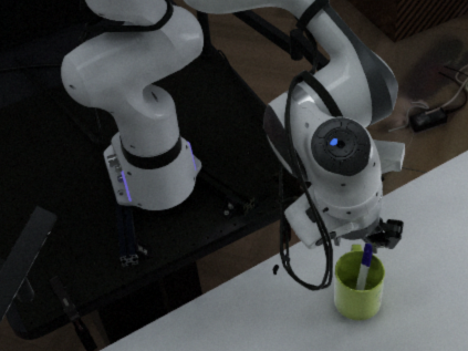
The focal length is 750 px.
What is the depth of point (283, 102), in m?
0.954
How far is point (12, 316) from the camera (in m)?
1.375
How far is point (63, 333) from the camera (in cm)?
219.1
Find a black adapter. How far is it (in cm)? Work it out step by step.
Location: (423, 125)
Opposite edges: (409, 126), (446, 114)
Size in pixels = √((446 − 409)² + (126 − 114)²) = 39 px
Real size ≈ 13.6 cm
Distance = focal length × real size / size in pixels = 750 × 13.6 / 39 = 261.5 cm
